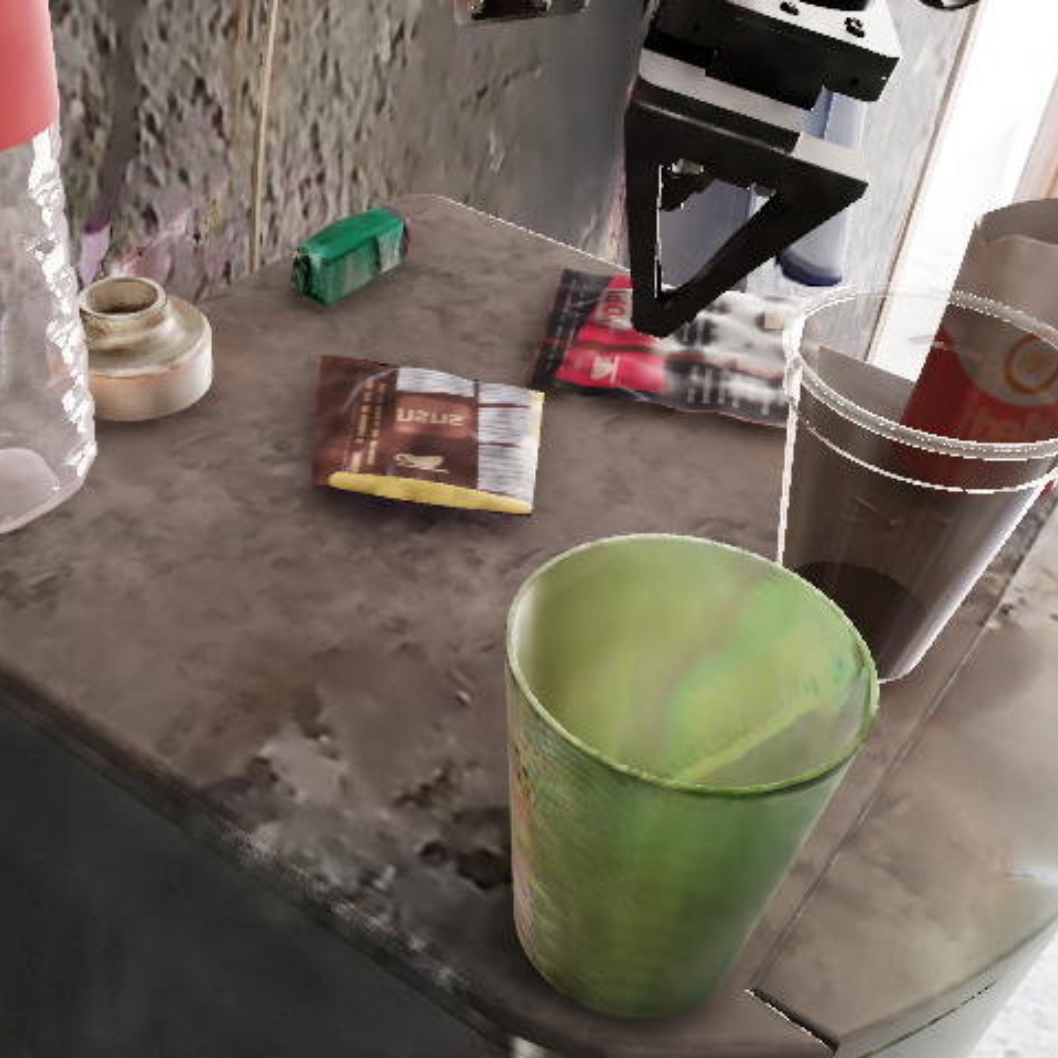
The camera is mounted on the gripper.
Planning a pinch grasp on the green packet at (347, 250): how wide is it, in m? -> 0.026 metres
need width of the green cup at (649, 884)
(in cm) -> 6.1 centimetres
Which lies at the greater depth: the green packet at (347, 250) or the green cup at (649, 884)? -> The green packet
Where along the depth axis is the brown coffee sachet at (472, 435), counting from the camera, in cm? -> 41.9 centimetres
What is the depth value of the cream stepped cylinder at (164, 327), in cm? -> 42.8 centimetres
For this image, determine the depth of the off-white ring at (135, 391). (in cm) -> 41.9 centimetres
